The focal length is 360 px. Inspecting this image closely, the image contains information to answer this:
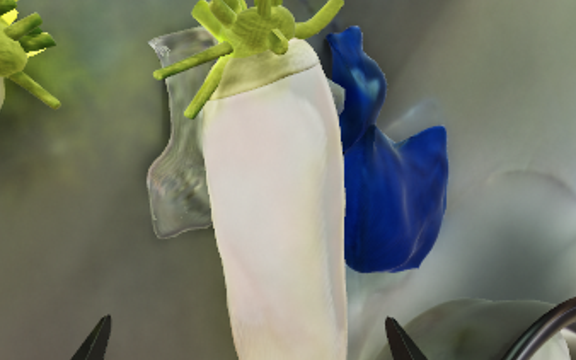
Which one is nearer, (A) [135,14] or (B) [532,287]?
(A) [135,14]

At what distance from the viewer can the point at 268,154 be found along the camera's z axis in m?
0.153

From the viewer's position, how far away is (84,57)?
0.179 metres

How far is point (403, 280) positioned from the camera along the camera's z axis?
33.3 cm

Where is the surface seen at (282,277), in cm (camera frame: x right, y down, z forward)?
(-0.6, 4.7, 17.7)

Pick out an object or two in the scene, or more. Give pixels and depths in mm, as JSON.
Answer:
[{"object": "white radish", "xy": [300, 224], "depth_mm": 166}]

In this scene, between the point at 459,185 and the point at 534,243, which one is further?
the point at 534,243

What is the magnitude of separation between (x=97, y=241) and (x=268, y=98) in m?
0.130

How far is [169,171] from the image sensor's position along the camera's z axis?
0.200m

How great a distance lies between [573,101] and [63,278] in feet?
1.818

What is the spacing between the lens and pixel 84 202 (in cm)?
18.5

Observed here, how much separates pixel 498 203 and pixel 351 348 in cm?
21.9

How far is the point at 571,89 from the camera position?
463 millimetres

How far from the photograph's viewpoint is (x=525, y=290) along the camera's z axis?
17.41 inches

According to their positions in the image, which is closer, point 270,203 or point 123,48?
point 270,203

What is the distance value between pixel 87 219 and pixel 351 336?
22.6cm

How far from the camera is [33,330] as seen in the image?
17.7 centimetres

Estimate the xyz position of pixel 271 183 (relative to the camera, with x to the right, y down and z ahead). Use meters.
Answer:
(-0.009, 0.001, 0.157)
